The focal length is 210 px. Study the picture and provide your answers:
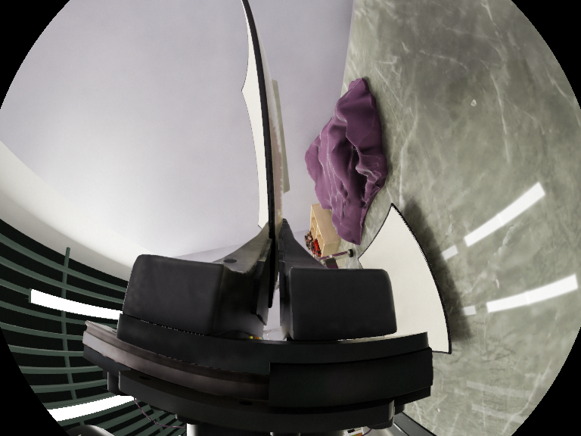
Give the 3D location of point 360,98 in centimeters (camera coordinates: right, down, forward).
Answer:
(11.0, -18.7, 28.8)

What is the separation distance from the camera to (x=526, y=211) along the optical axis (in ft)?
0.306

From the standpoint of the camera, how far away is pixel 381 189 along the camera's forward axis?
0.347 metres

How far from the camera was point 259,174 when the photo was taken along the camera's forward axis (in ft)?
0.984

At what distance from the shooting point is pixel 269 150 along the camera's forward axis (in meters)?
0.098

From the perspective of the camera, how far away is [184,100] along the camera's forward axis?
34.2 centimetres

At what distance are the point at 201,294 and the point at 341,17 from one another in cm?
43.7

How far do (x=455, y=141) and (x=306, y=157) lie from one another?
1.385 ft

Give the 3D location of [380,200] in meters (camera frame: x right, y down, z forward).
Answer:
(0.161, -0.030, 0.358)

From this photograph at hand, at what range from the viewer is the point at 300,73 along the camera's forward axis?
35.9cm

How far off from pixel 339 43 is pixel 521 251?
42.4cm

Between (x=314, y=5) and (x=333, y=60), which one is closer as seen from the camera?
(x=314, y=5)

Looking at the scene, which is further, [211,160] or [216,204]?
[216,204]

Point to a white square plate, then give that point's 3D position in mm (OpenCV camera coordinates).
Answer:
[268, 148], at (-10, -33, 98)

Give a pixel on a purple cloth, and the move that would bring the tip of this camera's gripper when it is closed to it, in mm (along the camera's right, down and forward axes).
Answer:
[334, 166], offset (87, -92, 230)

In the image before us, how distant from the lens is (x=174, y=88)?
12.17 inches

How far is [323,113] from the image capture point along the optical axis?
47.8 centimetres

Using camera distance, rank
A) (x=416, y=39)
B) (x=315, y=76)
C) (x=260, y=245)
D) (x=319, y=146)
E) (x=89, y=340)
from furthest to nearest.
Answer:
(x=319, y=146)
(x=315, y=76)
(x=416, y=39)
(x=260, y=245)
(x=89, y=340)

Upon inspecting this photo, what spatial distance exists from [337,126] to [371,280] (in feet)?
1.215
